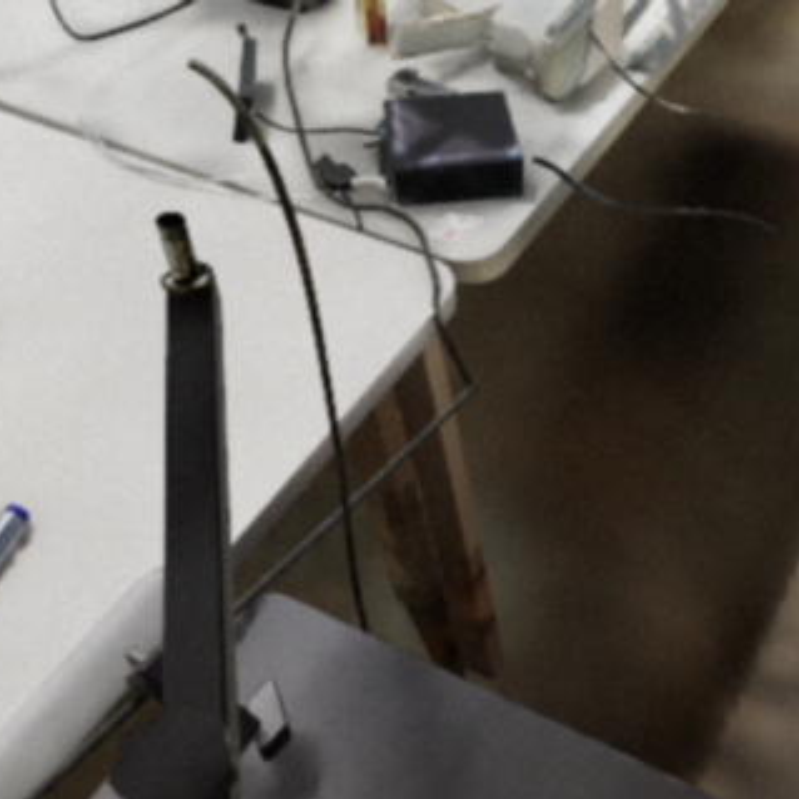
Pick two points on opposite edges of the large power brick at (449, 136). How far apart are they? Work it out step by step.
Real size: about 11.9 cm
Opposite edges: (381, 141), (515, 133)
Size in the image = sqrt((515 - 381)^2 + (141 - 133)^2) = 134 px
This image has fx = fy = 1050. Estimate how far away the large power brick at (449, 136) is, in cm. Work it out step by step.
Distance from the camera = focal length * real size / size in the image = 1050 * 11.9 / 134 = 93.2 cm
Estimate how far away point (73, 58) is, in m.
1.06
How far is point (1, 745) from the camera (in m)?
0.58
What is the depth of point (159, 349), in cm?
78.3
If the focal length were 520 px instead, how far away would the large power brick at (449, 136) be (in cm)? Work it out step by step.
Distance from the camera = focal length * real size / size in the image = 520 * 11.9 / 134 = 46.2 cm
